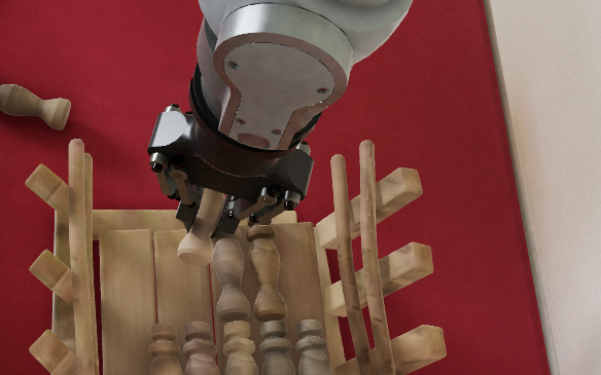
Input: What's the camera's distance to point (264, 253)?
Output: About 34.8 inches.
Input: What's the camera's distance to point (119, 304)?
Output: About 34.2 inches.
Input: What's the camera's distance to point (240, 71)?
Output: About 21.5 inches.
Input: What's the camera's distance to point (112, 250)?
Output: About 34.8 inches.
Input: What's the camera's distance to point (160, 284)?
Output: About 34.7 inches.
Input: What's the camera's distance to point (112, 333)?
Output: About 33.8 inches.
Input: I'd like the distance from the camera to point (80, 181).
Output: About 32.5 inches.
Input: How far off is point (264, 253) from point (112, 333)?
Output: About 4.5 inches.
